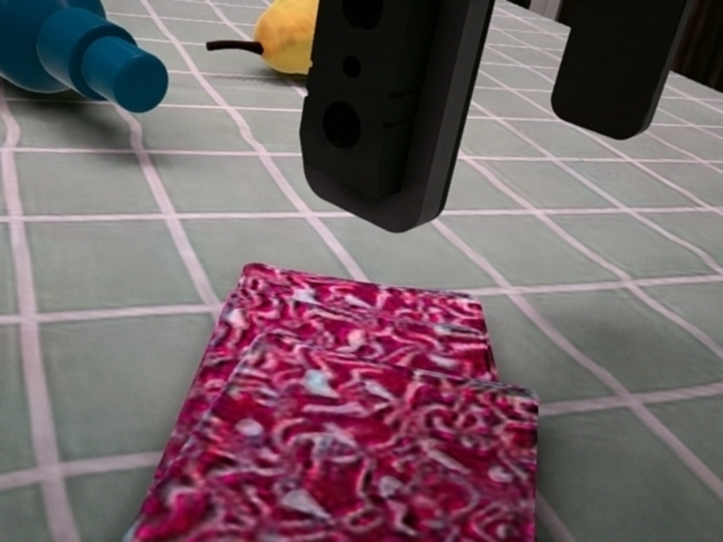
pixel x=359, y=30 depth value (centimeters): 11
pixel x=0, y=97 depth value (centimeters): 29
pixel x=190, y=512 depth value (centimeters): 12
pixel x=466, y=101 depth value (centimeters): 11
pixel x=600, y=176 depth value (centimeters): 32
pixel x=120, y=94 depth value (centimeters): 24
